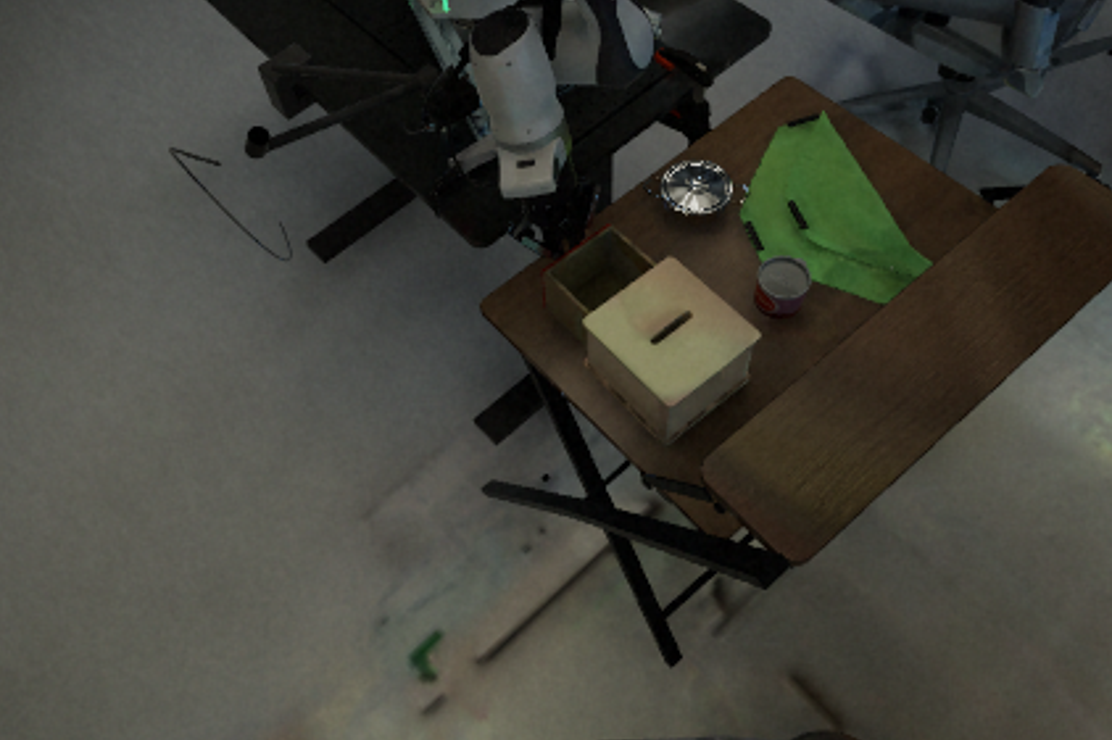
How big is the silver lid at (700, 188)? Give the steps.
Actual span ≈ 9.6 cm
Edges: (662, 188), (731, 188)
Span in pixels = 731 - 662 = 69 px
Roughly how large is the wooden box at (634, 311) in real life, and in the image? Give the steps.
Actual span ≈ 26.6 cm
Edges: (572, 249), (723, 400)
Span in pixels = sqrt((723 - 572)^2 + (400 - 249)^2) = 214 px
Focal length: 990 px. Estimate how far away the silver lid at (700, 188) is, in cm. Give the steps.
Distance from the camera = focal length * actual span / span in pixels = 990 * 9.6 / 69 = 137.7 cm
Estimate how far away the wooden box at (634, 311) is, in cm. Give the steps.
Distance from the camera = focal length * actual span / span in pixels = 990 * 26.6 / 214 = 123.1 cm
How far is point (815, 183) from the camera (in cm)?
140.3
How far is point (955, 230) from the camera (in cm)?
134.2
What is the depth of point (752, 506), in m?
1.03
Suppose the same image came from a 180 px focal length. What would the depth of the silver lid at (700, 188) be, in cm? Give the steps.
Distance from the camera = focal length * actual span / span in pixels = 180 * 9.6 / 69 = 25.0 cm
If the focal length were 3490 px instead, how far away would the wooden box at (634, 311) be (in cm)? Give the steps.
Distance from the camera = focal length * actual span / span in pixels = 3490 * 26.6 / 214 = 433.8 cm
